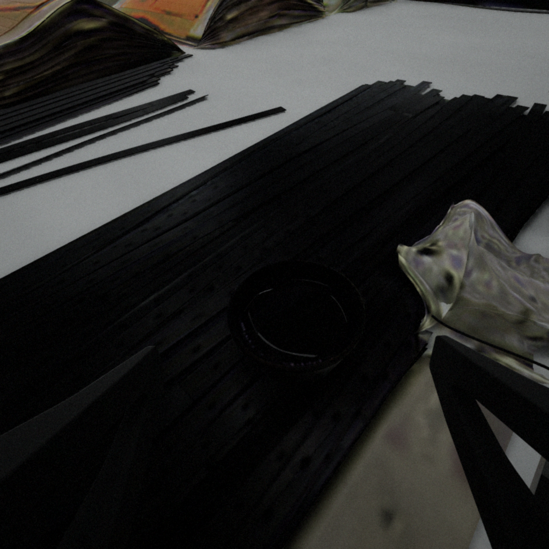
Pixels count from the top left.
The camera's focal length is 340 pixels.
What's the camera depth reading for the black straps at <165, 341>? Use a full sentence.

From where the picture was taken, the black straps at <165, 341> are about 0.194 m away.

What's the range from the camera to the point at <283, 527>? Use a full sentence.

The image puts the point at <283, 527> at a depth of 0.128 m.

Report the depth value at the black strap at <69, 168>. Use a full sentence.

From where the picture was taken, the black strap at <69, 168> is about 0.360 m away.

